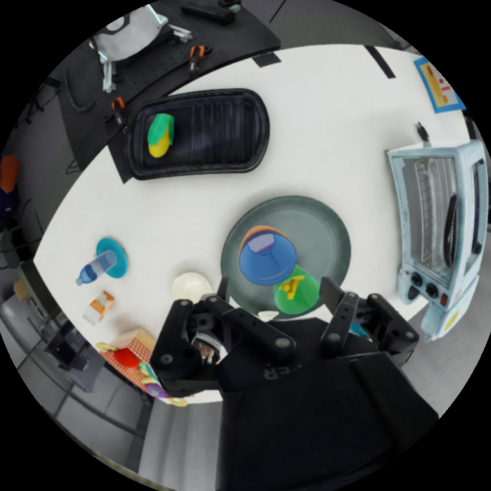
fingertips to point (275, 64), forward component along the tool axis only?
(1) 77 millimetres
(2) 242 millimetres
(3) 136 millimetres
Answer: 3
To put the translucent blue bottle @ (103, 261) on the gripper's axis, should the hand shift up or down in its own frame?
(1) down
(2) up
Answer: 1
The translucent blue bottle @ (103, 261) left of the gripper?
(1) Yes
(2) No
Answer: 1
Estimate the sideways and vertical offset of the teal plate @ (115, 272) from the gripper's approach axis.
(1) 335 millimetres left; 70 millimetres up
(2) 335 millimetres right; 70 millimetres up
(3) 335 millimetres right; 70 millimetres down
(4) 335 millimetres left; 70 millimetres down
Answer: 4
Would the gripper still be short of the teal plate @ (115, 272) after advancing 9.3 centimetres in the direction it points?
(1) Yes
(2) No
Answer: 1
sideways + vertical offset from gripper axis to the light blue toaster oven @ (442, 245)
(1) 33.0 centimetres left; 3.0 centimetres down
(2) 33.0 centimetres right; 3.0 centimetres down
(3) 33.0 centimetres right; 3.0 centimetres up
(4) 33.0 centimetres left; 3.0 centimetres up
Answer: 3
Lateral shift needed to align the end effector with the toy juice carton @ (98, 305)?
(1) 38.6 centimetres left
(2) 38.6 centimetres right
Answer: 1
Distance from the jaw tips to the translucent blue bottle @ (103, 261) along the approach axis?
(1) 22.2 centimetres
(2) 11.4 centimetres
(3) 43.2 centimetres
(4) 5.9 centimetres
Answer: 2
